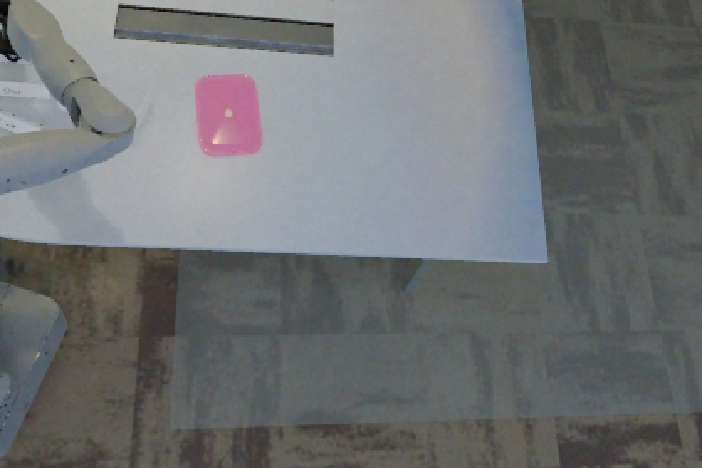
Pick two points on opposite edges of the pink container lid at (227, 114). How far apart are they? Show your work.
True span ≈ 16.8 cm
Endpoints: (196, 117), (259, 112)
Span in pixels = √((259 - 196)² + (117 - 112)²) = 63 px
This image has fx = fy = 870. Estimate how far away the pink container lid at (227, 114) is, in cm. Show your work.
Depth = focal length · true span / span in pixels = 870 · 16.8 / 63 = 232.0 cm
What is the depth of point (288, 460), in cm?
297.5
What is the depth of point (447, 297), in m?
3.356
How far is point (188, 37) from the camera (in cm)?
244.3
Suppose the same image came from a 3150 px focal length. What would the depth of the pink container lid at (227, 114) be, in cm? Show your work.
Depth = focal length · true span / span in pixels = 3150 · 16.8 / 63 = 840.0 cm
